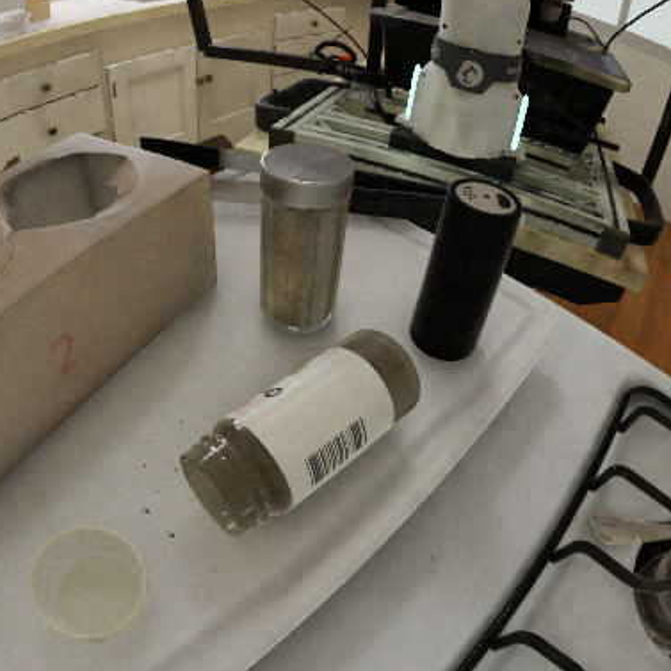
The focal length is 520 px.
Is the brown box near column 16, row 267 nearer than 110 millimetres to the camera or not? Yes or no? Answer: No.
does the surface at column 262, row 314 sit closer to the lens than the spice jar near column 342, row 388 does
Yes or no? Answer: No.
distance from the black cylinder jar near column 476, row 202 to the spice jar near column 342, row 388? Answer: 105 millimetres.
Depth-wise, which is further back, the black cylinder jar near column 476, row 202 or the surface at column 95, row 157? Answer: The surface at column 95, row 157.
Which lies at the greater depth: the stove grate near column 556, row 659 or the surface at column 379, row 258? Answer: The surface at column 379, row 258.
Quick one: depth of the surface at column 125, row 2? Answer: 1429 millimetres.
